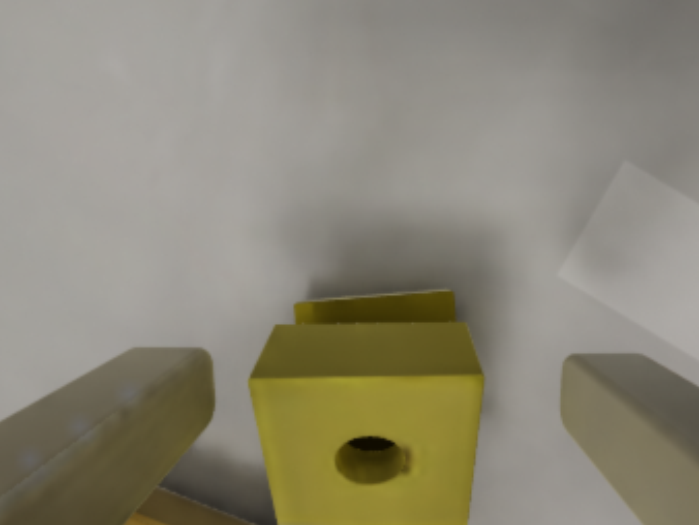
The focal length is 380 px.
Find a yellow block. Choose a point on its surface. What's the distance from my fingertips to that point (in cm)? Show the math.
Where the fingertips would meet: pixel (387, 384), depth ≈ 8.6 cm
Yellow block: pixel (371, 387), depth ≈ 8.0 cm
Ahead = object depth - fingertip depth = 8.0 - 8.6 = -0.6 cm
Right of the fingertips ≈ -0.3 cm
Down from the fingertips ≈ -0.1 cm
Straight-line distance = √(ahead² + right² + down²) = √((-0.6)² + (-0.3)² + (-0.1)²) = 0.7 cm
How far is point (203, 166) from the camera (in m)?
0.129
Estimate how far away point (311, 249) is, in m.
0.128
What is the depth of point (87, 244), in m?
0.128
